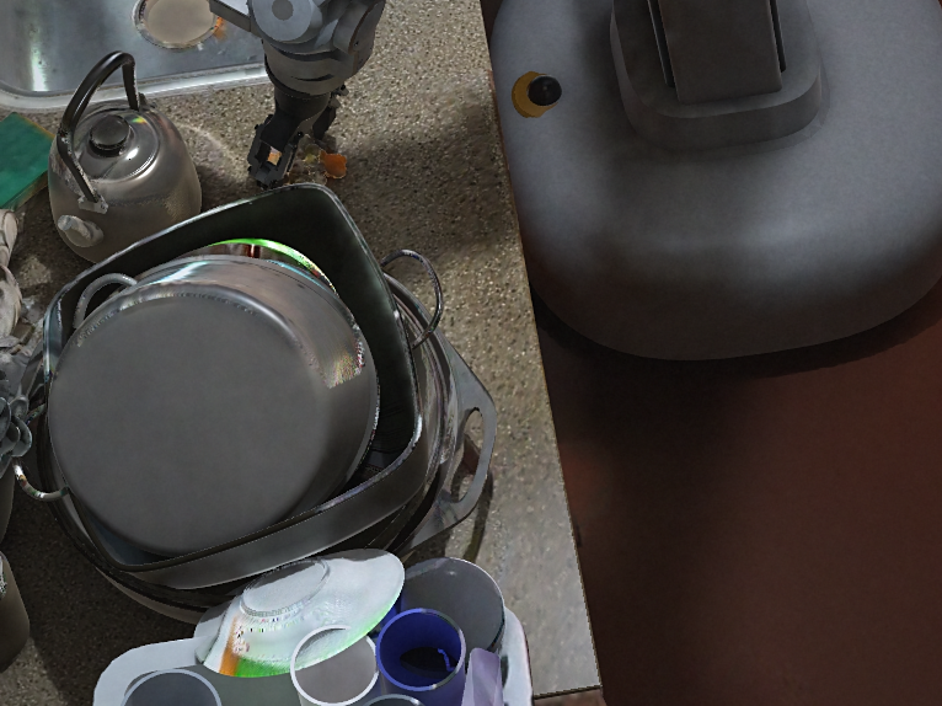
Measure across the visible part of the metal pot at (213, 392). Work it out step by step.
True size ~ 26.6 cm
Edge pixels: (51, 444), (368, 345)
Apparent size = sqrt((368 - 51)**2 + (444 - 345)**2) = 332 px
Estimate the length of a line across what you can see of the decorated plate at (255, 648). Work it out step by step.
True size ~ 17.2 cm
Edge pixels: (201, 663), (401, 563)
Apparent size = sqrt((401 - 201)**2 + (663 - 563)**2) = 224 px
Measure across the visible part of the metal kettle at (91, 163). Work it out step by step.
True size ~ 12.1 cm
Edge pixels: (48, 185), (173, 124)
Apparent size = sqrt((173 - 48)**2 + (185 - 124)**2) = 139 px
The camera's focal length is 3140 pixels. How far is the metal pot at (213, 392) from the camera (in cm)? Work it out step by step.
Depth = focal length * true size / apparent size = 3140 * 26.6 / 332 = 251.6 cm
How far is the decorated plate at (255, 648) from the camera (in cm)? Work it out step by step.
Depth = focal length * true size / apparent size = 3140 * 17.2 / 224 = 241.1 cm
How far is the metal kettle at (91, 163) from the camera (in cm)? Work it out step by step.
Depth = focal length * true size / apparent size = 3140 * 12.1 / 139 = 273.3 cm
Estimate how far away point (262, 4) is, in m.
2.552
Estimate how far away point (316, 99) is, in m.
2.698
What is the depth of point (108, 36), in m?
3.142
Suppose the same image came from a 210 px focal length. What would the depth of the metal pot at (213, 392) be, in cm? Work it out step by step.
Depth = focal length * true size / apparent size = 210 * 26.6 / 332 = 16.8 cm
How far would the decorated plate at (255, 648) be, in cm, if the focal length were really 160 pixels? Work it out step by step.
Depth = focal length * true size / apparent size = 160 * 17.2 / 224 = 12.3 cm
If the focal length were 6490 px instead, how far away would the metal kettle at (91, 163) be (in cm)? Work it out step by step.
Depth = focal length * true size / apparent size = 6490 * 12.1 / 139 = 565.0 cm
